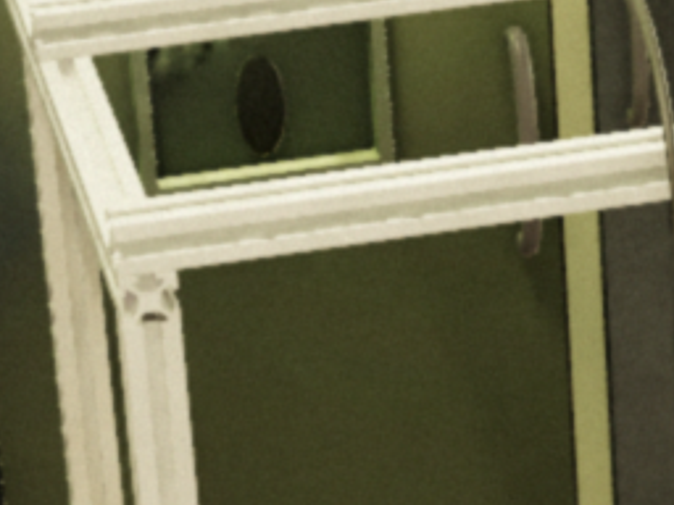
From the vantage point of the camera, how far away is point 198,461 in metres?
2.208

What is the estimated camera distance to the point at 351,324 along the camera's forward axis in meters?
2.194

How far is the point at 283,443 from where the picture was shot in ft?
7.261

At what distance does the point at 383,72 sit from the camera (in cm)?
212.9

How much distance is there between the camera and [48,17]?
1660 mm

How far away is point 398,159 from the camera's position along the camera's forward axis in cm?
216.4

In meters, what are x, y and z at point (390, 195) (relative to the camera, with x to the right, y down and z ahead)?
(0.018, -0.019, 1.484)

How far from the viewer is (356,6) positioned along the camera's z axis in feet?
5.519

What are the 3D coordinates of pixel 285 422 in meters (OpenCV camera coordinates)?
(-0.026, 0.086, 2.209)

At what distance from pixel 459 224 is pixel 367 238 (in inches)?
1.27

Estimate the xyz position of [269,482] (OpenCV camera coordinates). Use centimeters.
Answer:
(-3.4, 11.7, 222.1)

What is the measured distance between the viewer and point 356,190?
148.2 cm

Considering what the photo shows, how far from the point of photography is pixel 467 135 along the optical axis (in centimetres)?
216.6

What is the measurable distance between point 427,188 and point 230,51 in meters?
0.648
